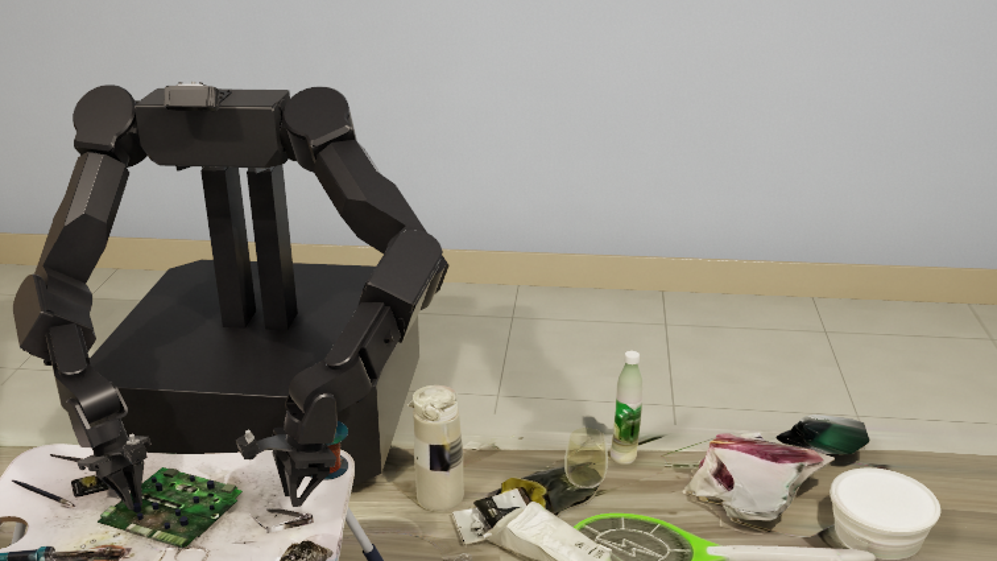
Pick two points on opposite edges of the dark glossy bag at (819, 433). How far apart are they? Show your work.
Actual size: about 16.4 cm
Edge pixels: (784, 431), (868, 438)
Size in pixels = sqrt((868 - 784)^2 + (438 - 431)^2) = 84 px
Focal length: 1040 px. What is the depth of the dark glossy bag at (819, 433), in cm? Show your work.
Distance from the camera = focal length * actual size / size in pixels = 1040 * 16.4 / 84 = 203.0 cm
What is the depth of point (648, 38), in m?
2.564
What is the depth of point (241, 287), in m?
2.175
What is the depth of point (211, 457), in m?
1.780
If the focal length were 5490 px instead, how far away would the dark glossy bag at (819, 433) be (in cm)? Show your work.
Distance from the camera = focal length * actual size / size in pixels = 5490 * 16.4 / 84 = 1071.9 cm
